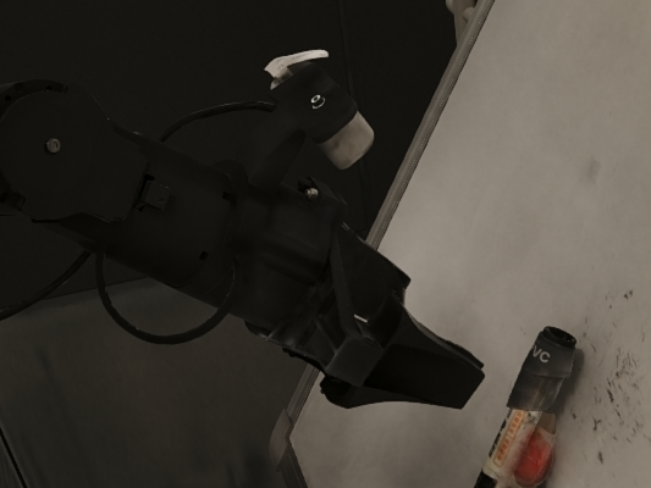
depth reading for the whiteboard marker seen at (x=518, y=467):
1.049 metres.
the spot at pixel (x=280, y=433) distance from lens:
1.383 metres.
farther item, the spot at pixel (x=403, y=428) vs the spot at pixel (x=128, y=231):
The spot at pixel (x=403, y=428).
farther from camera (the spot at pixel (x=242, y=127) vs the spot at pixel (x=641, y=83)):
The spot at pixel (x=242, y=127).
the spot at pixel (x=131, y=195) depth:
0.901 metres.
the spot at pixel (x=607, y=415) depth from viewpoint:
1.017 metres.
